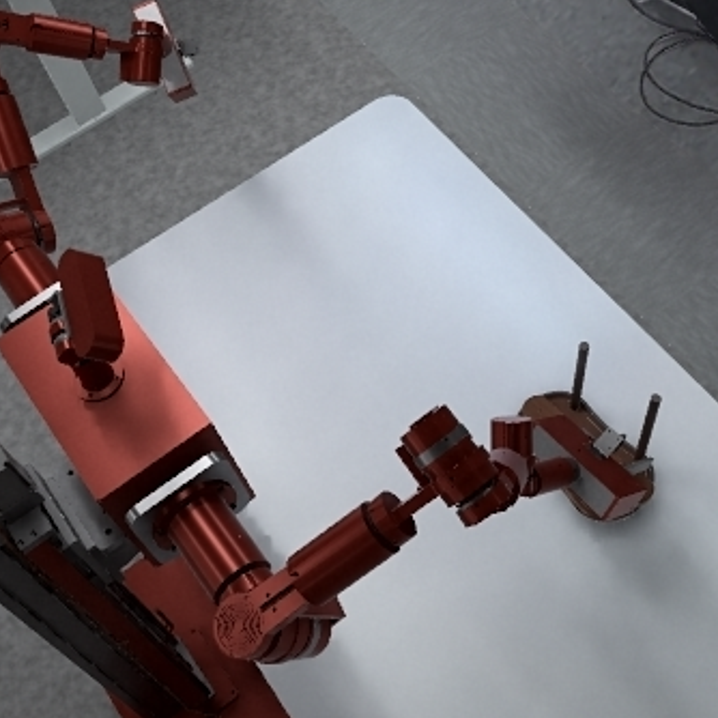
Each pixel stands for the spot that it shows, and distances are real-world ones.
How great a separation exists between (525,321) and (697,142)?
1322 millimetres

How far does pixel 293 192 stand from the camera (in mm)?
2271

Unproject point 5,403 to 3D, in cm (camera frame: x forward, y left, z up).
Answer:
(309.5, 88.2, -11.0)

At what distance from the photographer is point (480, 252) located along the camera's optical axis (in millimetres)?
2128

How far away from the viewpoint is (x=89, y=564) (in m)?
1.728

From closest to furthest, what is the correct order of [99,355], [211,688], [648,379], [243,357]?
[99,355]
[648,379]
[243,357]
[211,688]

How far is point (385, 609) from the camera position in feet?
6.016

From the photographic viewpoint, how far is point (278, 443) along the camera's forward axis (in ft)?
6.588

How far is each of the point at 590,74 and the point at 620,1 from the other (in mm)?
281

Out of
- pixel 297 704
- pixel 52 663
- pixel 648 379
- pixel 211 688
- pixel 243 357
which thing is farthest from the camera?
pixel 52 663

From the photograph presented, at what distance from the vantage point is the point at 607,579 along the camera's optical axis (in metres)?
1.796

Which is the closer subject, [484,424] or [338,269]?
[484,424]

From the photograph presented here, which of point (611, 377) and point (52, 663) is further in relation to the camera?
point (52, 663)

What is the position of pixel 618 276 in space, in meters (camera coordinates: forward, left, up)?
(2.964, -0.624, 0.200)

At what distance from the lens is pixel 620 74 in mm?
3283

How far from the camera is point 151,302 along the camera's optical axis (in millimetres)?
2200

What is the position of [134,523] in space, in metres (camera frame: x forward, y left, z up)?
(1.506, 0.273, -0.199)

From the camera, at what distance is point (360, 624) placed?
1829 mm

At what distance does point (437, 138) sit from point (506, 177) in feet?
3.060

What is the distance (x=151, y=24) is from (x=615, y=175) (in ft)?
5.038

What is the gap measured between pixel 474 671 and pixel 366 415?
0.453 meters

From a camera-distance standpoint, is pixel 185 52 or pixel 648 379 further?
pixel 185 52

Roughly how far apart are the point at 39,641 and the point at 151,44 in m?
1.437
